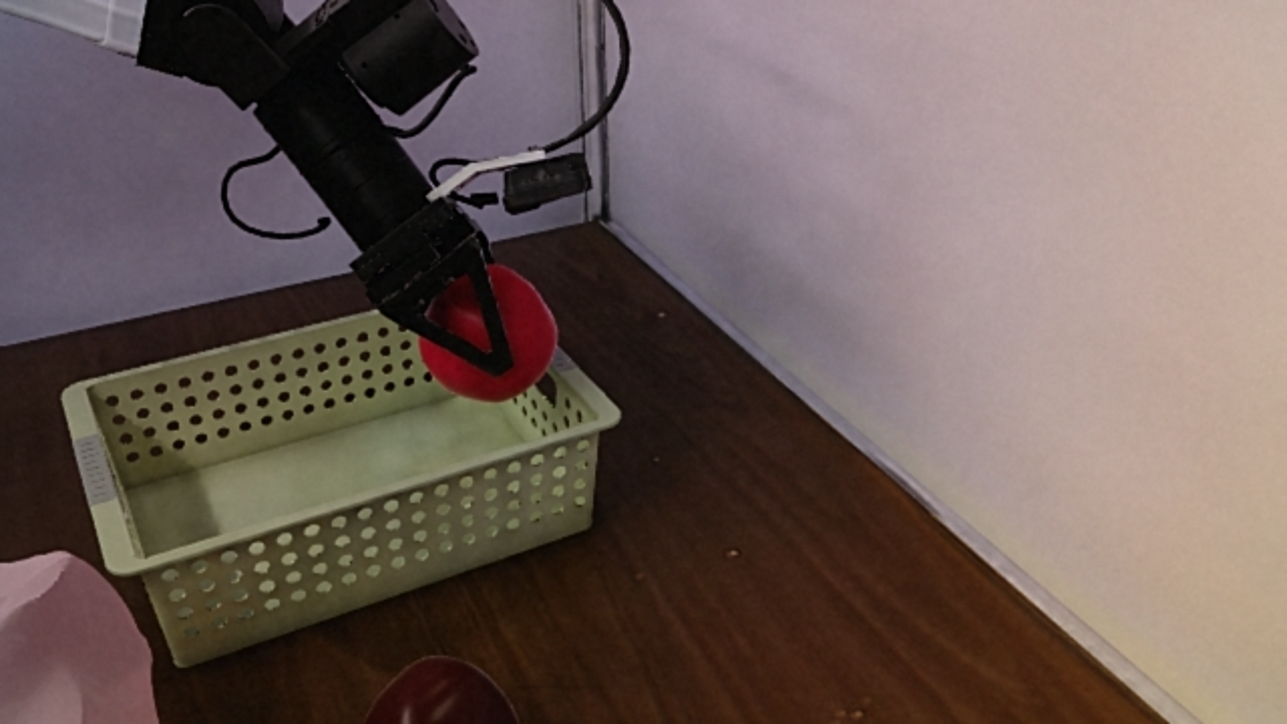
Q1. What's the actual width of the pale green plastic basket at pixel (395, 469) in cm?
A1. The pale green plastic basket at pixel (395, 469) measures 29.6 centimeters across.

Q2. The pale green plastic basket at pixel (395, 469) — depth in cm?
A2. From the viewpoint of this photo, the pale green plastic basket at pixel (395, 469) is 83.7 centimeters away.

